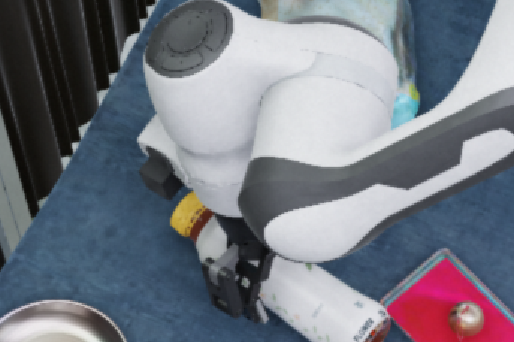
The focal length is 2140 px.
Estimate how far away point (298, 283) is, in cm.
179.8
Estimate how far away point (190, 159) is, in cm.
161.1
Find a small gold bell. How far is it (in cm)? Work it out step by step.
Location: (466, 320)
Edge pixels: (454, 305), (477, 332)
Apparent size = √((477 - 454)² + (332 - 305)²) = 35 px
Real size ≈ 3.1 cm
Depth = focal length · real size / apparent size = 2140 · 3.1 / 35 = 189.5 cm
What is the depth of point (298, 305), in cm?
179.7
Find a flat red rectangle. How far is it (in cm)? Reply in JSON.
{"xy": [423, 321], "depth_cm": 183.8}
